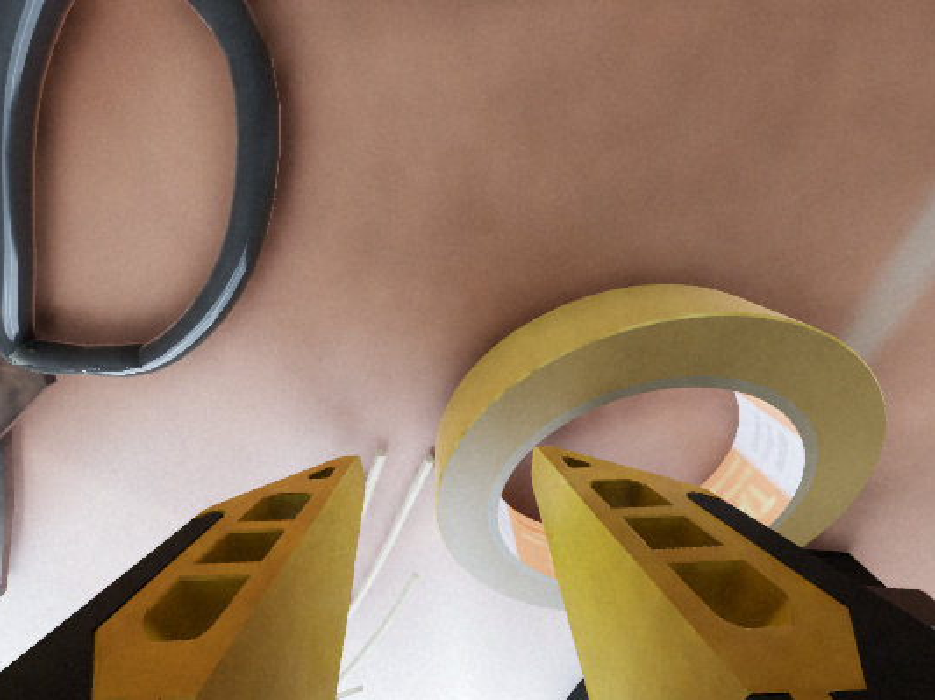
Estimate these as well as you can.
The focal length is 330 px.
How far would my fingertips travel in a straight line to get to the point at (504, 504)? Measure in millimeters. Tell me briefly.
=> Around 33 millimeters to the point at (504, 504).
